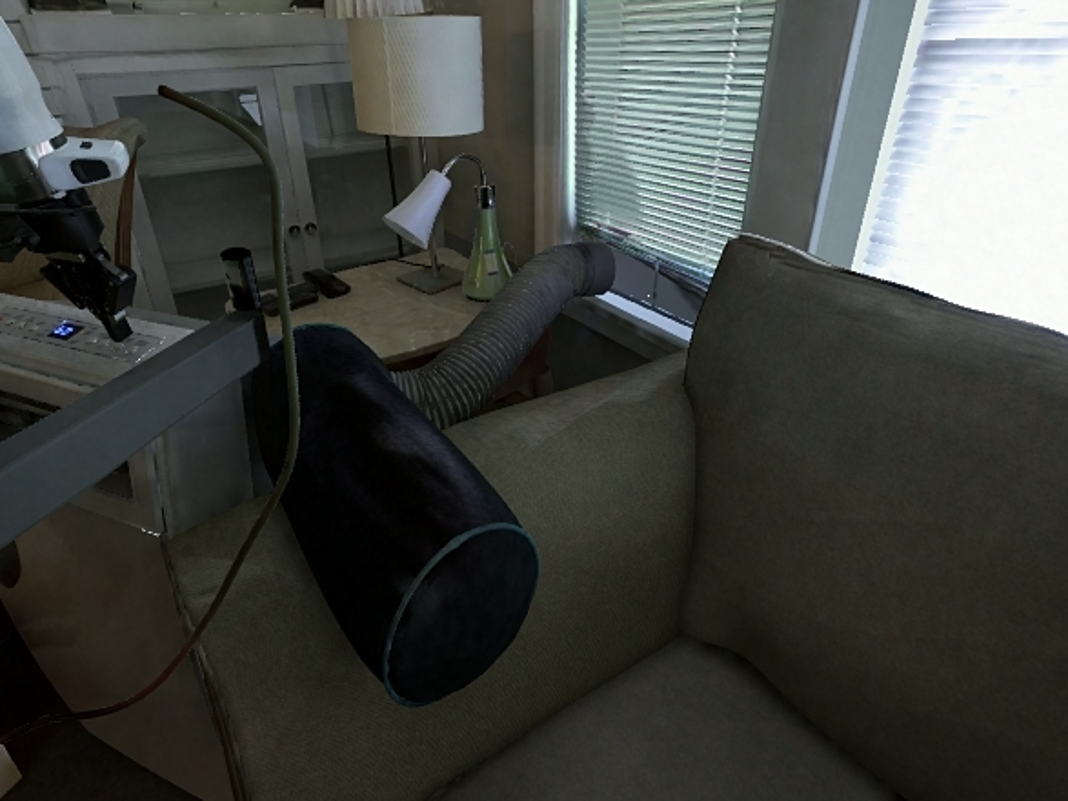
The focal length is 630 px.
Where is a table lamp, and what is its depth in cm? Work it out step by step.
Location: (397, 60)
Opposite edges: (354, 99), (483, 95)
Apparent span = √((483 − 354)² + (99 − 95)²) = 129 px
True span ≈ 28.7 cm
Depth = focal length × true span / apparent span = 630 × 28.7 / 129 = 140.2 cm
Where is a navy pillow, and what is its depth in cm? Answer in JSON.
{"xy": [406, 603], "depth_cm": 45.3}
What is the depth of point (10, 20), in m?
1.540
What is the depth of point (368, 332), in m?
1.390
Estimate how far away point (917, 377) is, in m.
0.593
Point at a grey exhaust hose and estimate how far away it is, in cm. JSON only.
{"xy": [466, 388], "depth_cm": 112.0}
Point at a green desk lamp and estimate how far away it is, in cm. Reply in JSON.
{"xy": [413, 219], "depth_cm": 129.4}
